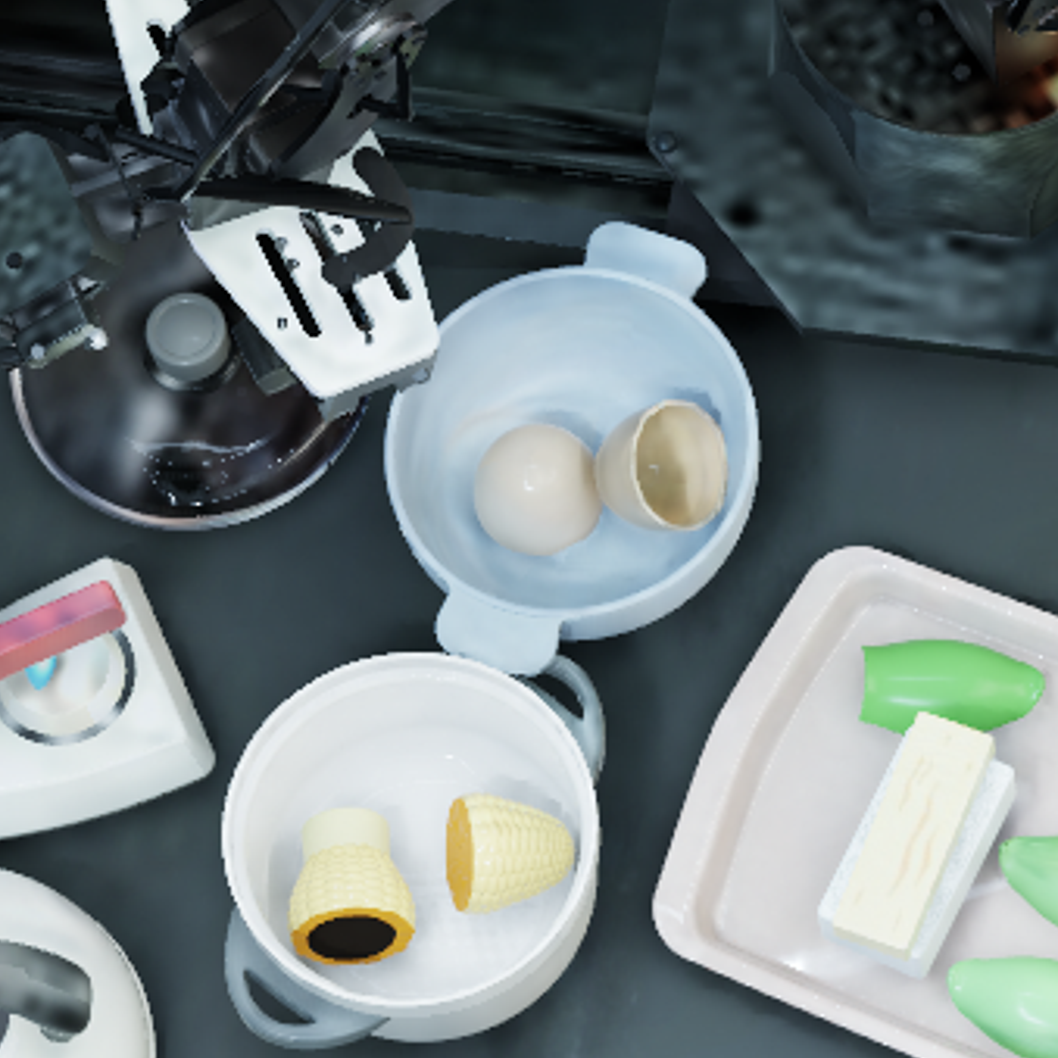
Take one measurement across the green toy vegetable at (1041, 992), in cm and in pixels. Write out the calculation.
True size ≈ 3.3 cm
Edge pixels: (1016, 1054), (1055, 958)
Apparent size = √((1055 - 1016)² + (1054 - 958)²) = 104 px
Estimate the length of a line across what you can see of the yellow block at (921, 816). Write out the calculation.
True size ≈ 7.7 cm
Edge pixels: (867, 947), (960, 724)
Apparent size = √((960 - 867)² + (947 - 724)²) = 242 px
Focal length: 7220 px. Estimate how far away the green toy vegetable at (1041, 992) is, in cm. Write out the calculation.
Depth = focal length · true size / apparent size = 7220 · 3.3 / 104 = 229.1 cm
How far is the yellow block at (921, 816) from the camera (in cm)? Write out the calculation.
Depth = focal length · true size / apparent size = 7220 · 7.7 / 242 = 229.7 cm
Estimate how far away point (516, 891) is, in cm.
226.0
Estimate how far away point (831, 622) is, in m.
2.300
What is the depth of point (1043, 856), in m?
2.256
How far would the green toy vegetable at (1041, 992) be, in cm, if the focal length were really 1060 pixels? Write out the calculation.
Depth = focal length · true size / apparent size = 1060 · 3.3 / 104 = 33.6 cm
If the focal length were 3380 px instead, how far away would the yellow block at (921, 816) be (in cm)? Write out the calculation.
Depth = focal length · true size / apparent size = 3380 · 7.7 / 242 = 107.5 cm
